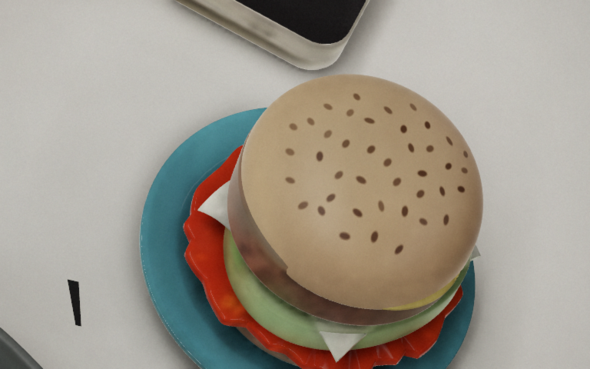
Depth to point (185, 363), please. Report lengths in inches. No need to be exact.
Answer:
22
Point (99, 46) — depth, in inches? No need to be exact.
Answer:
24
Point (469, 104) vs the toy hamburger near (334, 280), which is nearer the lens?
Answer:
toy hamburger near (334, 280)
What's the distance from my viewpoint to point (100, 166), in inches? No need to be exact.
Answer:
23
